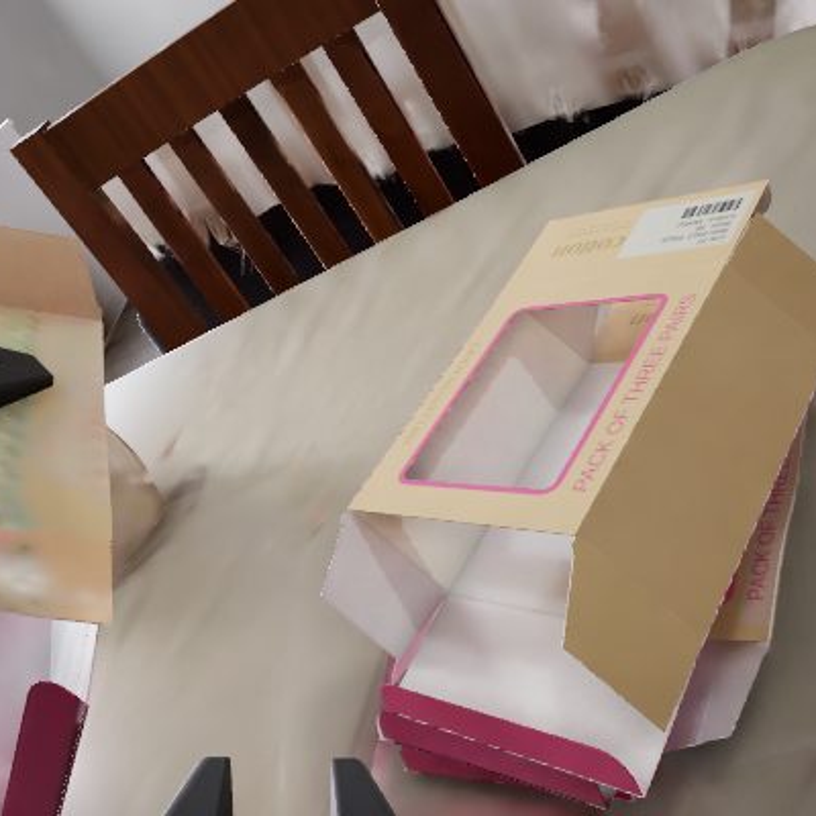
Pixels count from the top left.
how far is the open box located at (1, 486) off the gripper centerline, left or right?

My estimate is 2.7 inches left.

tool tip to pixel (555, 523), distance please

It's 7.0 inches.

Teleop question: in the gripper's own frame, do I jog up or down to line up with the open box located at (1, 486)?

Move the gripper down.

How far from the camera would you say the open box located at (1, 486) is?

I'd estimate 8.8 inches.

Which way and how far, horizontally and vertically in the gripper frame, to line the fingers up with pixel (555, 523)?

Aligning the claw with pixel (555, 523) in the gripper's own frame takes 3.0 inches right and 2.0 inches down.

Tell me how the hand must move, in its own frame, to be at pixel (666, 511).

Move the gripper 4.3 inches right, 2.0 inches down and 6.3 inches forward.

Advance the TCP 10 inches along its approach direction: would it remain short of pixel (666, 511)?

no

